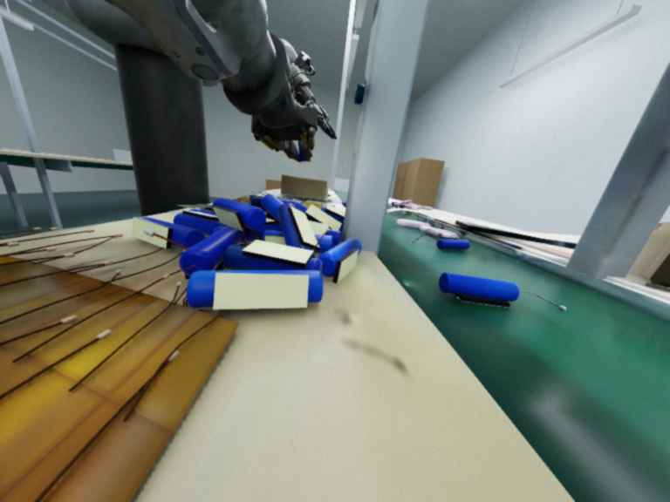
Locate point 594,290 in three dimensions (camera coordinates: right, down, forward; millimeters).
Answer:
(342, 52, 271)

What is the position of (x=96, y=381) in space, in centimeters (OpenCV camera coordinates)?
(-7.4, 4.0, 6.4)

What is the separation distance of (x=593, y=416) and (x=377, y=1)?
0.332 m

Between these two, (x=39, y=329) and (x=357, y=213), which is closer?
(x=39, y=329)

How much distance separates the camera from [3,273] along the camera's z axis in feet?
0.340

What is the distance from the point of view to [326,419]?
6.5cm

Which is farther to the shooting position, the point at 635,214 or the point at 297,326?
the point at 635,214

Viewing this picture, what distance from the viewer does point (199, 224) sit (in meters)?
0.211

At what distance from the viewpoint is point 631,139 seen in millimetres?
253

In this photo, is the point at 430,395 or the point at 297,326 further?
the point at 297,326

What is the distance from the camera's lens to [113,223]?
0.738 feet

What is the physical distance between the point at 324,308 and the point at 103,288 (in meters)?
0.115

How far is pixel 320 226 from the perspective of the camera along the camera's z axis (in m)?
0.236

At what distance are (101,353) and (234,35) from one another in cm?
20.1

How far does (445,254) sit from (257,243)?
1.066ft

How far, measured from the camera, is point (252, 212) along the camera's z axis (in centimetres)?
17.3

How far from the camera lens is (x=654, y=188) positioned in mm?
236
